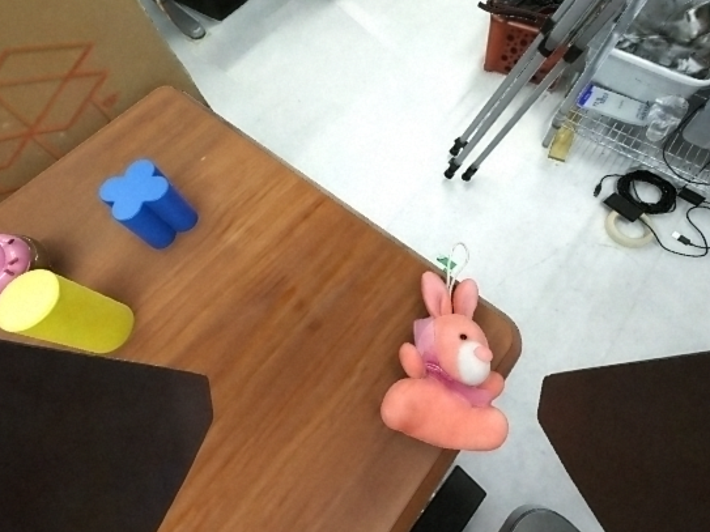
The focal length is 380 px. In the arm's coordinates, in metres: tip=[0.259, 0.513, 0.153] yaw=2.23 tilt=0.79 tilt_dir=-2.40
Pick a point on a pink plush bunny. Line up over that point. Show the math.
Pink plush bunny: pixel (439, 413)
Spot straight below the gripper: (385, 410)
Offset right in the picture: about 0.024 m
Offset up in the picture: about -0.001 m
Picture right, in the arm's axes = (cos(yaw), sin(yaw)) = (cos(2.23), sin(2.23)) = (-0.612, 0.790)
Picture up, in the arm's axes = (-sin(yaw), cos(yaw)) = (-0.790, -0.612)
Move = offset right * picture right + offset up * picture up = 0.024 * (-0.612, 0.790) + (-0.001) * (-0.790, -0.612) = (-0.014, 0.020) m
Goal = tip + move = (0.259, 0.513) + (-0.014, 0.020) = (0.245, 0.533) m
Distance to move = sqrt((-0.014)^2 + 0.020^2) = 0.024 m
Lined up before the move (within 0.02 m)? 0.024 >= 0.02, so no
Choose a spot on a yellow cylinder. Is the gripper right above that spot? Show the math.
Yellow cylinder: pixel (43, 294)
Spot straight below the gripper: (385, 410)
Offset right in the picture: about -0.158 m
Offset up in the picture: about 0.049 m
Picture right, in the arm's axes = (cos(yaw), sin(yaw)) = (cos(2.23), sin(2.23)) = (-0.612, 0.790)
Picture up, in the arm's axes = (-sin(yaw), cos(yaw)) = (-0.790, -0.612)
Move = offset right * picture right + offset up * picture up = -0.158 * (-0.612, 0.790) + 0.049 * (-0.790, -0.612) = (0.058, -0.155) m
Goal = tip + move = (0.259, 0.513) + (0.058, -0.155) = (0.317, 0.358) m
Distance to move = sqrt(0.058^2 + (-0.155)^2) = 0.165 m
Lined up (within 0.02 m)? 0.165 >= 0.02, so no
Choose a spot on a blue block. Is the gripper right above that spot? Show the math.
Blue block: pixel (166, 216)
Spot straight below the gripper: (385, 410)
Offset right in the picture: about -0.133 m
Offset up in the picture: about 0.111 m
Picture right, in the arm's axes = (cos(yaw), sin(yaw)) = (cos(2.23), sin(2.23)) = (-0.612, 0.790)
Picture up, in the arm's axes = (-sin(yaw), cos(yaw)) = (-0.790, -0.612)
Move = offset right * picture right + offset up * picture up = -0.133 * (-0.612, 0.790) + 0.111 * (-0.790, -0.612) = (-0.006, -0.173) m
Goal = tip + move = (0.259, 0.513) + (-0.006, -0.173) = (0.253, 0.340) m
Distance to move = sqrt((-0.006)^2 + (-0.173)^2) = 0.173 m
Lined up (within 0.02 m)? 0.173 >= 0.02, so no
